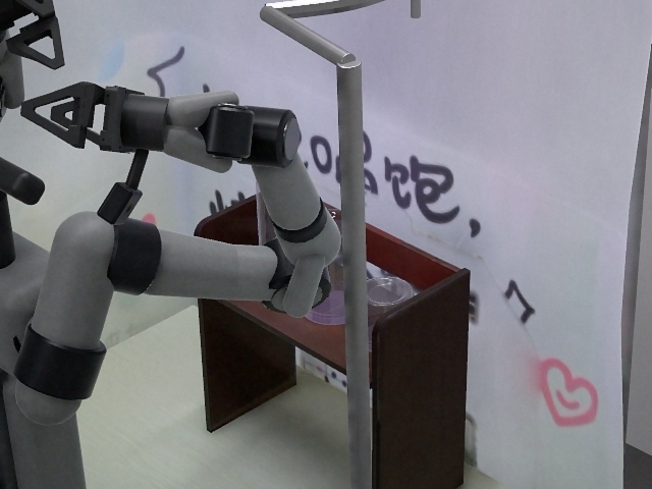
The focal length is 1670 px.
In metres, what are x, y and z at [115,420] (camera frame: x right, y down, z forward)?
(-0.345, 0.288, 2.736)

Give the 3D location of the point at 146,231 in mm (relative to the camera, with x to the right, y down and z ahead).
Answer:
(-208, -15, 1930)

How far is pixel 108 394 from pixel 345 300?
4.219ft

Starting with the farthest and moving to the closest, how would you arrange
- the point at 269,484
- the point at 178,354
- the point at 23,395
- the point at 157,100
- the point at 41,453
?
the point at 178,354
the point at 269,484
the point at 41,453
the point at 23,395
the point at 157,100

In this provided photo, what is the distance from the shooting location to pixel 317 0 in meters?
1.57

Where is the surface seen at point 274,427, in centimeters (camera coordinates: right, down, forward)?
(-8.3, 29.6, 270.5)

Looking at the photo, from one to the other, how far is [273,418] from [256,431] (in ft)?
0.14

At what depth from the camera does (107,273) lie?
190.3 centimetres

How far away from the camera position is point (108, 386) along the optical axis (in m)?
2.82

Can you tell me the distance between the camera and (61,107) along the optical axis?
5.936 ft

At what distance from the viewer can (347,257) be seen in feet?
5.11

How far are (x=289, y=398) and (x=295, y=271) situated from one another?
831 millimetres

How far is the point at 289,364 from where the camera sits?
2772 mm

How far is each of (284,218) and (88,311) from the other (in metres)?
0.25

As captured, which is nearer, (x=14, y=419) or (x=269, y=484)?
(x=14, y=419)

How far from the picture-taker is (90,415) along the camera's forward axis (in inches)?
108.28

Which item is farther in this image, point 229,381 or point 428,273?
point 229,381

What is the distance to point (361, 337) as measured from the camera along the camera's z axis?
63.13 inches

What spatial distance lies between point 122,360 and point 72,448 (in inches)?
30.53

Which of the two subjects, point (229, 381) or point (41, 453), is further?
point (229, 381)

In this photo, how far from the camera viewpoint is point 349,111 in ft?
4.85

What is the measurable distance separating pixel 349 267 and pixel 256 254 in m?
0.45

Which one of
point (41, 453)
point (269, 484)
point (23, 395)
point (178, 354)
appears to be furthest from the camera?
point (178, 354)
